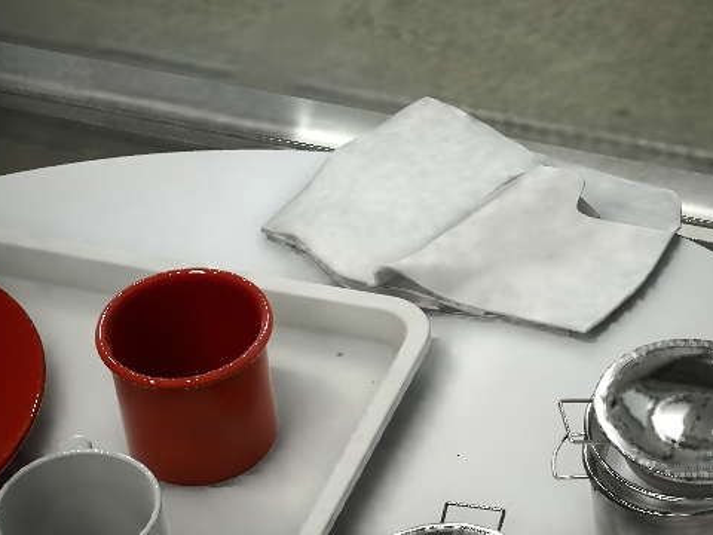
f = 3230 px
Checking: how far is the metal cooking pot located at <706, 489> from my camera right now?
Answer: About 1.53m
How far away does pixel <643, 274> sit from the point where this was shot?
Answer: About 1.76m
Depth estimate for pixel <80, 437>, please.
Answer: About 1.59m
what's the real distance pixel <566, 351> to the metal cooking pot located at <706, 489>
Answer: About 0.22m
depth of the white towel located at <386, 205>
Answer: About 1.81m
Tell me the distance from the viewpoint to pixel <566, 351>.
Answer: About 1.74m
